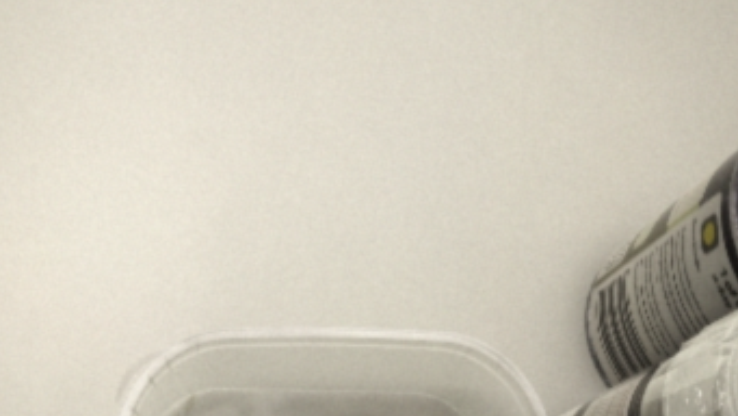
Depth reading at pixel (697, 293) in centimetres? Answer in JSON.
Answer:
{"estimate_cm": 28.8}
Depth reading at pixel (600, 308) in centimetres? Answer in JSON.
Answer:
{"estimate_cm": 34.9}
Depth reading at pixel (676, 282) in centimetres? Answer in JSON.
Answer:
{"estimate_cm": 29.8}
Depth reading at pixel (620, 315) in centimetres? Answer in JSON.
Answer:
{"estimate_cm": 33.4}
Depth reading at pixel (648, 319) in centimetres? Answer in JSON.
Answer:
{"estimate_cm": 31.6}
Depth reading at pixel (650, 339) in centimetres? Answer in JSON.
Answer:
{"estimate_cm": 31.8}
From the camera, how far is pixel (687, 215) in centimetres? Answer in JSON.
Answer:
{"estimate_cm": 29.8}
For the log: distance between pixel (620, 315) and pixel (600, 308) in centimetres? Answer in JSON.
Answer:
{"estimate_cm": 1.6}
